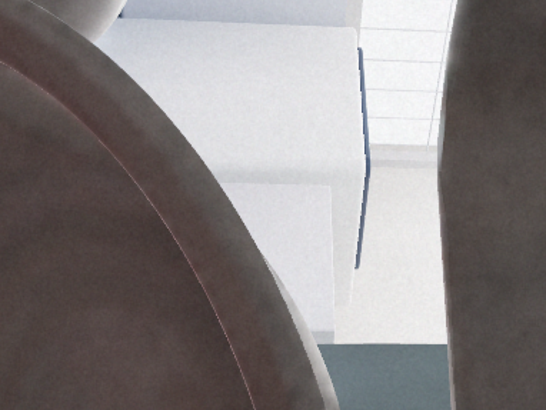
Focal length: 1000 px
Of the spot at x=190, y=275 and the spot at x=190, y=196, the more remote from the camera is the spot at x=190, y=275.
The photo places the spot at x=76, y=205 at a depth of 15.6 cm.
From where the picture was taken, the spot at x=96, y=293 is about 15.9 cm away.
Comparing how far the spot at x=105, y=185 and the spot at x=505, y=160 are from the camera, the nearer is the spot at x=105, y=185.
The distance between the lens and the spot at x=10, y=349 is 17.0 cm.
